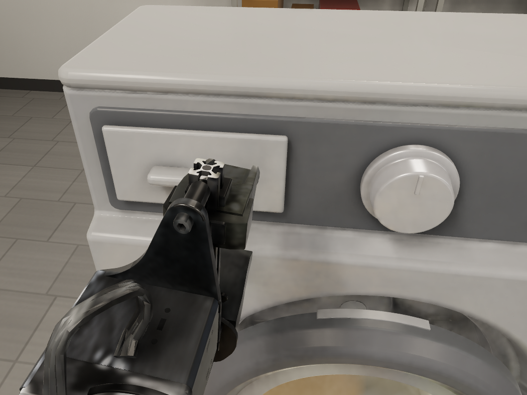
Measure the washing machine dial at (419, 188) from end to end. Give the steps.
Actual size ≈ 4.8 cm
Endpoints: (360, 188), (459, 188)
Apparent size = 459 - 360 = 99 px
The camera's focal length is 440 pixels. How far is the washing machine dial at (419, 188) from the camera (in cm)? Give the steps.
Distance = focal length × actual size / apparent size = 440 × 4.8 / 99 = 21.3 cm
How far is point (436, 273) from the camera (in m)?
0.246
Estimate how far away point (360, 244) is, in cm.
25.4
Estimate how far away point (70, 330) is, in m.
0.109
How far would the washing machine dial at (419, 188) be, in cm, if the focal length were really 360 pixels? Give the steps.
Distance = focal length × actual size / apparent size = 360 × 4.8 / 99 = 17.5 cm
